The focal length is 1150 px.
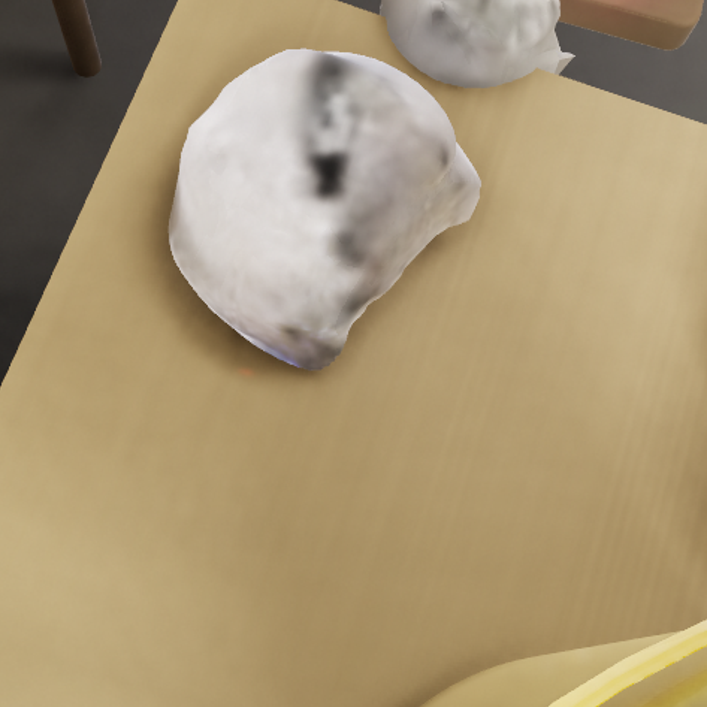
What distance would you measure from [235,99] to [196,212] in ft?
0.13

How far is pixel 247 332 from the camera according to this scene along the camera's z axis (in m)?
0.40

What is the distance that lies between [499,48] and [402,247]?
0.326ft

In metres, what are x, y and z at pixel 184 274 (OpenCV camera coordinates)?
(-0.059, -0.028, 0.400)

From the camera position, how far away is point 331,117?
14.39 inches

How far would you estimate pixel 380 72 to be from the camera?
0.38 m

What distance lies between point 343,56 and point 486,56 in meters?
0.07

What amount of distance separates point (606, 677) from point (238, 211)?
24.7cm

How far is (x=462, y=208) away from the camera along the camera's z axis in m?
0.40

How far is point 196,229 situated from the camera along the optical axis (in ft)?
1.28

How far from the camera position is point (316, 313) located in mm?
377

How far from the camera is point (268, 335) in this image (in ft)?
1.30

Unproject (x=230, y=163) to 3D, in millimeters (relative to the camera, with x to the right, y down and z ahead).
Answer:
(-40, -61, 371)

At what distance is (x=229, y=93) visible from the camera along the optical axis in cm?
39.2

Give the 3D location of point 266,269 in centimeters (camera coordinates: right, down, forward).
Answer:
(-2.8, -2.7, 37.3)

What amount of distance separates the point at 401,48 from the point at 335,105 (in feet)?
0.28

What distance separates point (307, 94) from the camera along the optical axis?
37.1cm
